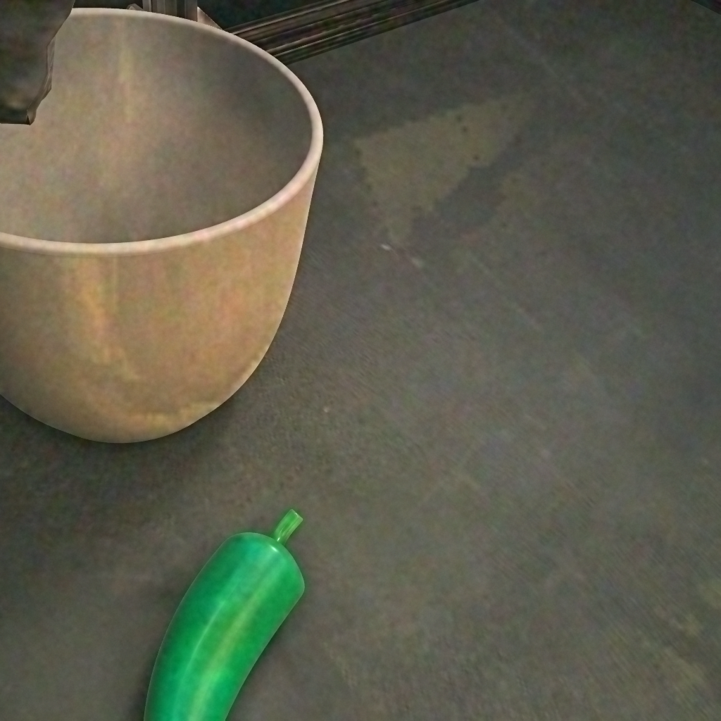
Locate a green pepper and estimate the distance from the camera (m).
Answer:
[246, 606], 0.236 m

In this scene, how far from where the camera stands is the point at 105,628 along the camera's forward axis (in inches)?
10.01

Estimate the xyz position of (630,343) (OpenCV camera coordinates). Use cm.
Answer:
(11.8, -0.7, 37.2)

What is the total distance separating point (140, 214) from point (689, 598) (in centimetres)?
24.5

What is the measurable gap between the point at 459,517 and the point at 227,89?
0.169m

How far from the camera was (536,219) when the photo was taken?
0.425 metres

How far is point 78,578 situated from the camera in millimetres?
264

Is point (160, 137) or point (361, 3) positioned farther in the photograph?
point (361, 3)

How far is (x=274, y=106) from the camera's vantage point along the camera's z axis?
27.9 centimetres

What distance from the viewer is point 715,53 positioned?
58.4 cm

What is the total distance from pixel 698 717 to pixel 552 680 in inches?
1.80

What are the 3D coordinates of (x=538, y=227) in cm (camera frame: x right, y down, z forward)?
(8.8, -6.6, 42.0)

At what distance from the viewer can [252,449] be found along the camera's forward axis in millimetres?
306

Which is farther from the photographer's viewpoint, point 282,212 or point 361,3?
point 361,3

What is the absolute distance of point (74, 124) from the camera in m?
0.303

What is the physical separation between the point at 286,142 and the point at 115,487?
5.07 inches

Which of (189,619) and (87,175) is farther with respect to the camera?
(87,175)

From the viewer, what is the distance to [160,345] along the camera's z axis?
23.5 cm
